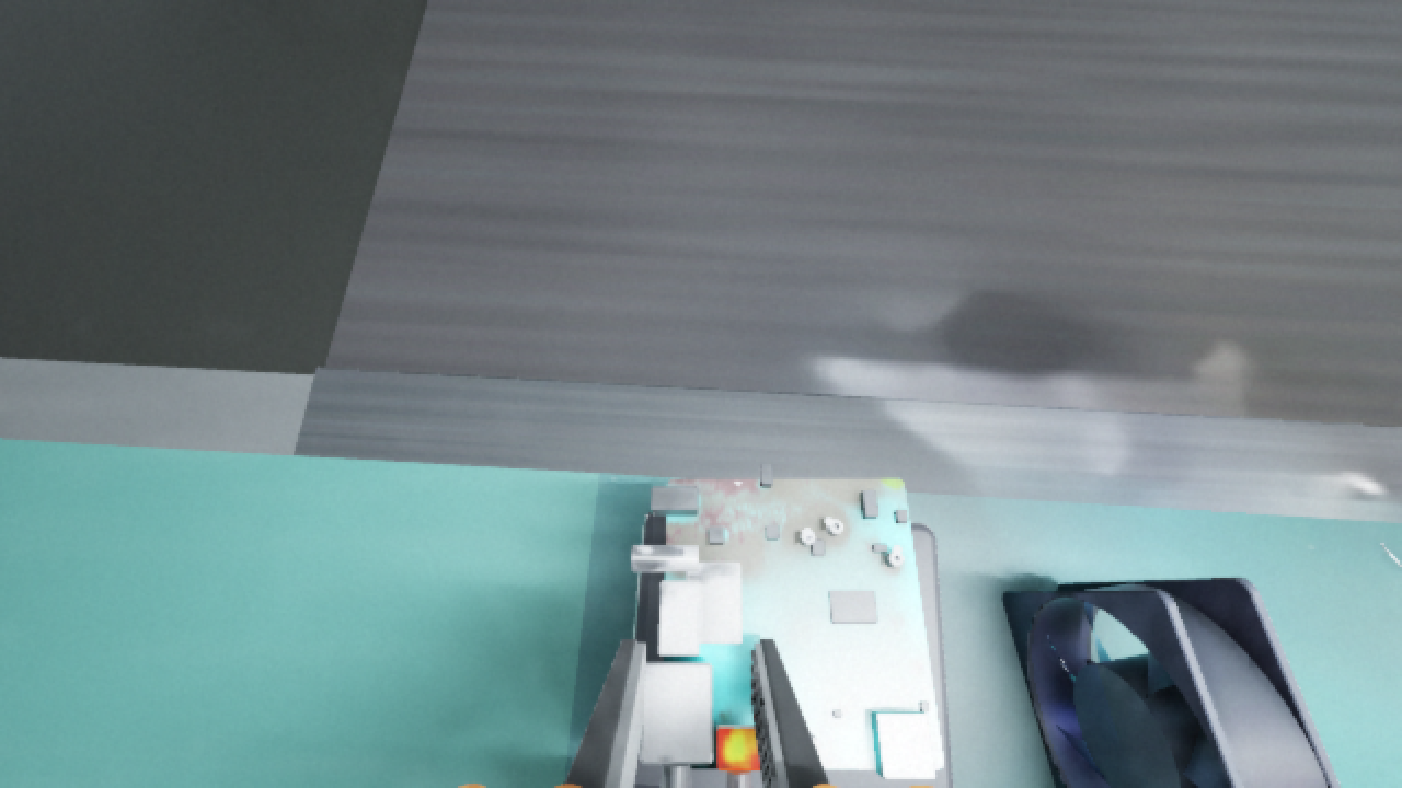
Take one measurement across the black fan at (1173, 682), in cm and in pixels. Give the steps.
Real span ≈ 13.4 cm
Edge pixels: (1025, 682), (1296, 682)
Span in the image = 1296 − 1025 = 271 px
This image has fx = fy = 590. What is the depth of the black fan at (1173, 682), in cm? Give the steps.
Distance = focal length × real span ÷ span in the image = 590 × 13.4 ÷ 271 = 29.2 cm
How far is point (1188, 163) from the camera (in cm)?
46.4
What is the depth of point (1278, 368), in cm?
40.8
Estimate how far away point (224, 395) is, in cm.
39.7
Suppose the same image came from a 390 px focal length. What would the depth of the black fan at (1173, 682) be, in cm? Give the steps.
Distance = focal length × real span ÷ span in the image = 390 × 13.4 ÷ 271 = 19.3 cm
